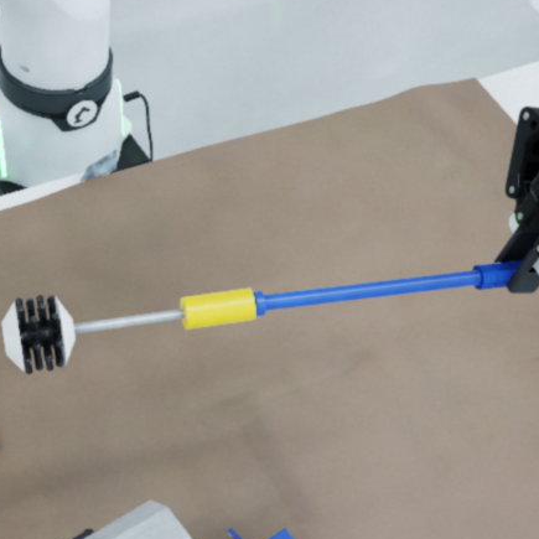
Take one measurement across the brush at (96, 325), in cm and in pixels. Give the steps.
Real size ≈ 15.5 cm
Endpoints: (4, 339), (255, 303)
Apparent size = √((255 − 4)² + (339 − 303)²) = 254 px
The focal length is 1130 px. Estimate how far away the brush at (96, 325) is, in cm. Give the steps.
Depth = focal length × real size / apparent size = 1130 × 15.5 / 254 = 69.0 cm
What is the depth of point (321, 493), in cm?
92.6
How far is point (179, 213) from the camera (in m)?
1.102
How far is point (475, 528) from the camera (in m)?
0.922
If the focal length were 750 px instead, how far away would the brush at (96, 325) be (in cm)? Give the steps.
Depth = focal length × real size / apparent size = 750 × 15.5 / 254 = 45.8 cm
